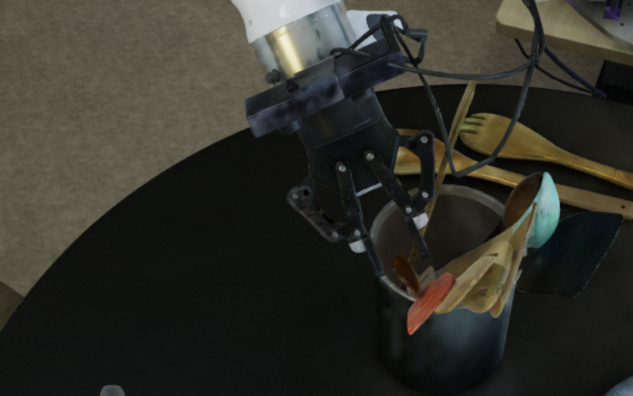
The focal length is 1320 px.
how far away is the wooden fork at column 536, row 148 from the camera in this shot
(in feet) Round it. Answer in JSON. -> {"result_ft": 5}
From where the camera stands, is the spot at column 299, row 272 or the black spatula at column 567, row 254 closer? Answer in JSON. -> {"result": "black spatula at column 567, row 254"}
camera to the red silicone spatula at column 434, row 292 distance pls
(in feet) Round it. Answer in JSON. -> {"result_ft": 4}
